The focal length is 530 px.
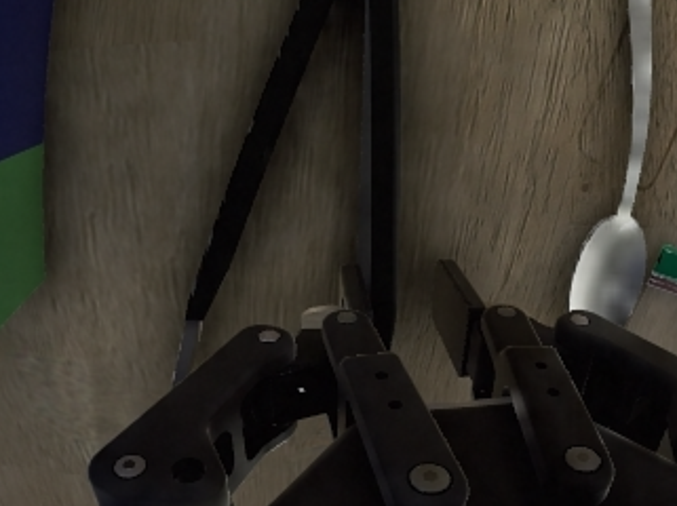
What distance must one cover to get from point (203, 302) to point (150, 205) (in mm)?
36

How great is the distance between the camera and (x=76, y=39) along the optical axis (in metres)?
0.137

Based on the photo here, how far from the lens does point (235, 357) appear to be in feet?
0.357

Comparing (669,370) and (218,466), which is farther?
(669,370)

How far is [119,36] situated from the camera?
13.9 cm

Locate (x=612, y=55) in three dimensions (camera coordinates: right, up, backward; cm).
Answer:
(9.4, 6.7, -15.5)

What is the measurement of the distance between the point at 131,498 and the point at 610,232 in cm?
17.1

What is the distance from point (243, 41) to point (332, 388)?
0.329 feet

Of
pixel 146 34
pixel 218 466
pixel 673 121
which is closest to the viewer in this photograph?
pixel 218 466

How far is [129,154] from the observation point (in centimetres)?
15.2

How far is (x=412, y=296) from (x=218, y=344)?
6.9 cm

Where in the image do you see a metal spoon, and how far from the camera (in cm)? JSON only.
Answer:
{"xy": [606, 283], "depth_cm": 18.3}

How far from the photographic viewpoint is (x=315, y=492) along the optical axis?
76 millimetres

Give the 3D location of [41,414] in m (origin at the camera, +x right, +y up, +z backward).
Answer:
(-0.120, -0.066, -0.183)

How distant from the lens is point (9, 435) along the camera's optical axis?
0.186 metres

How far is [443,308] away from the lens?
6.25 inches

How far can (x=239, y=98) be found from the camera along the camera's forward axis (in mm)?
150

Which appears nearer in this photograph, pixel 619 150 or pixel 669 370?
pixel 669 370
